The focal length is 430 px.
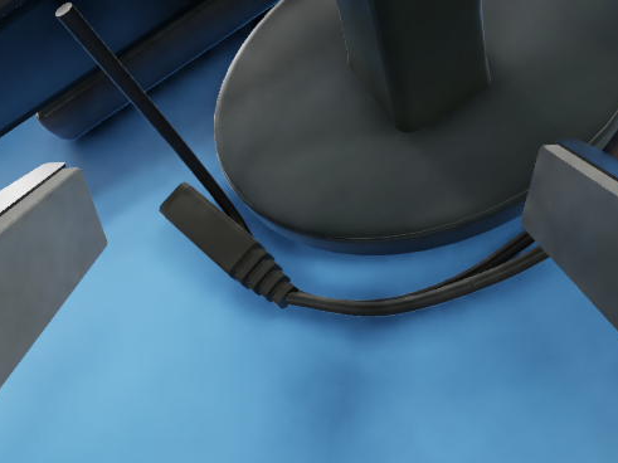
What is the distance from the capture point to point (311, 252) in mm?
163

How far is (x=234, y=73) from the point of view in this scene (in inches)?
8.15

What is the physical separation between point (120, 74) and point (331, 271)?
8.9 cm

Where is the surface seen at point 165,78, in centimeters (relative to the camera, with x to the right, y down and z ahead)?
(-7.9, -8.1, 24.8)

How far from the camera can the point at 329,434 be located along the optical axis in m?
0.13

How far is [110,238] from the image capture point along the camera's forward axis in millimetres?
205

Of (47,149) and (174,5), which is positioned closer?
(174,5)

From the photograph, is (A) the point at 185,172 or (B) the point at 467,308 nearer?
(B) the point at 467,308

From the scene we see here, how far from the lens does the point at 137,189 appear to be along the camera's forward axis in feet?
0.70

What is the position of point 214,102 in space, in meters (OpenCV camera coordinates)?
(-0.048, -0.062, 0.224)

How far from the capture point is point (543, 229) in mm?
84

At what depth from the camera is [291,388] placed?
5.53 inches

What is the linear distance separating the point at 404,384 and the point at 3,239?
110 mm

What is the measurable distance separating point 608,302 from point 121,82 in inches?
4.84

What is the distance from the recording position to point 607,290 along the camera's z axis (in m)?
0.07

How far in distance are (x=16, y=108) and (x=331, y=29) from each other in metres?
0.12

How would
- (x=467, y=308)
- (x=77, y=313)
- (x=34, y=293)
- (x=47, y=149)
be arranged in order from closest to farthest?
1. (x=34, y=293)
2. (x=467, y=308)
3. (x=77, y=313)
4. (x=47, y=149)

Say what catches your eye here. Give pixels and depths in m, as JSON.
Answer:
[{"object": "cable connector", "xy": [210, 232], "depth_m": 0.156}]
